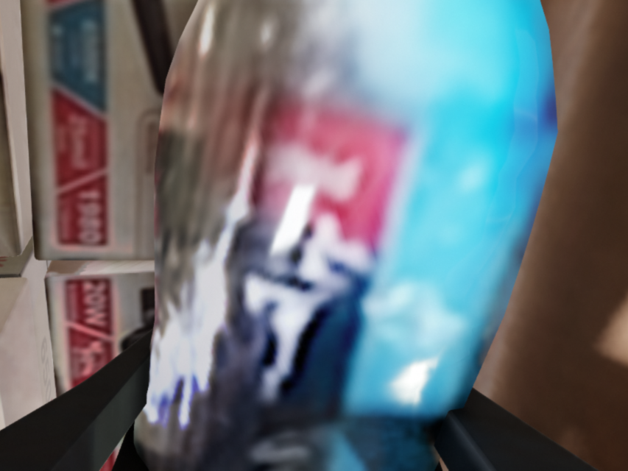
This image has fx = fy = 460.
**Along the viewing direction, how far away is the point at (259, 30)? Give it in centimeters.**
6.0 centimeters

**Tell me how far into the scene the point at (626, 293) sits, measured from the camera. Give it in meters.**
0.092 meters

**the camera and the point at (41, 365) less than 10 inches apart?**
yes

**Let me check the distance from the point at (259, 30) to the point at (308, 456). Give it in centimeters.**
6.7 centimeters

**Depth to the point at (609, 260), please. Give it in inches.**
3.7 inches

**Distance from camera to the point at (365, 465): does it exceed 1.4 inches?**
yes

